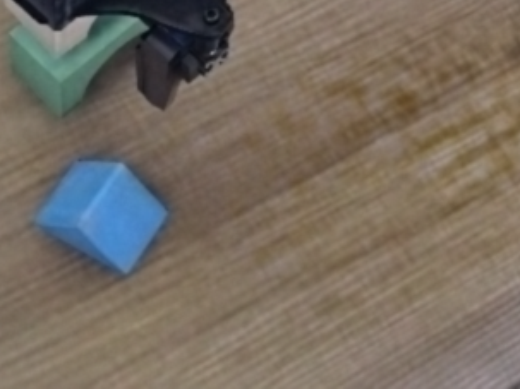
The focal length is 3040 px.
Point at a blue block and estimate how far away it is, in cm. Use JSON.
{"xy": [107, 201], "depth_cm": 110.4}
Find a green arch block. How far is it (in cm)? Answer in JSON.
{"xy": [102, 38], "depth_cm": 112.3}
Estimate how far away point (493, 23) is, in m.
1.18
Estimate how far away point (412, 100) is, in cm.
115.8
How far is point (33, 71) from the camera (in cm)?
112.7
